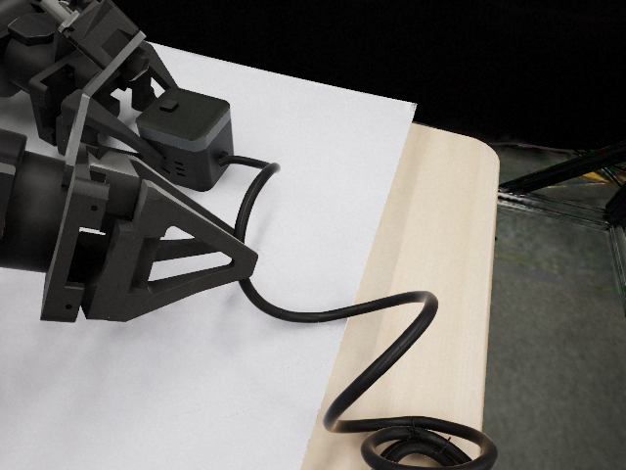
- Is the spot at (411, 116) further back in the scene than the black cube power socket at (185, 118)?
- Yes
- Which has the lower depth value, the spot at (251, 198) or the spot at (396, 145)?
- The spot at (251, 198), I think.
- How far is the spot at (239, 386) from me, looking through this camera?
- Estimated at 27.3 centimeters.
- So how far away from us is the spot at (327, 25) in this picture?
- Its depth is about 135.6 centimeters.
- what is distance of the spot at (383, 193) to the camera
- The depth is 39.0 centimeters.
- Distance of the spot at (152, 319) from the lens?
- I'd say 29.8 centimeters.
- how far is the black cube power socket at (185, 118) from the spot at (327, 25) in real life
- roughly 116.0 centimeters
